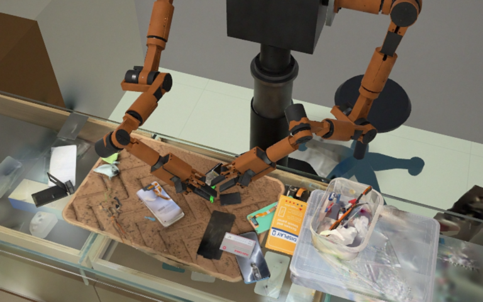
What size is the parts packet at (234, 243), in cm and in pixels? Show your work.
True size ≈ 9.4 cm
Edges: (223, 240), (252, 250)
Size in the image = sqrt((252 - 223)^2 + (250 - 240)^2) = 31 px
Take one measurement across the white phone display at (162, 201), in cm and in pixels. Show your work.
True size ≈ 7.4 cm
Edges: (151, 211), (169, 196)
Size in the image = sqrt((169 - 151)^2 + (211 - 196)^2) = 23 px
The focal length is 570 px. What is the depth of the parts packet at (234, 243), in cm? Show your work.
Depth = focal length * true size / size in the image = 570 * 9.4 / 31 = 172.8 cm
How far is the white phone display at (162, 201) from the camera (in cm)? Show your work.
Depth = focal length * true size / size in the image = 570 * 7.4 / 23 = 183.4 cm
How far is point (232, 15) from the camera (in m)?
1.71
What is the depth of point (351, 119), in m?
1.73
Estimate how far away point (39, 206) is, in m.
1.80
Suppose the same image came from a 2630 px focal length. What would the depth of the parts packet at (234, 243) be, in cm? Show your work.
Depth = focal length * true size / size in the image = 2630 * 9.4 / 31 = 797.5 cm
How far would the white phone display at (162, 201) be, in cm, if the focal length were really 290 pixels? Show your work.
Depth = focal length * true size / size in the image = 290 * 7.4 / 23 = 93.3 cm
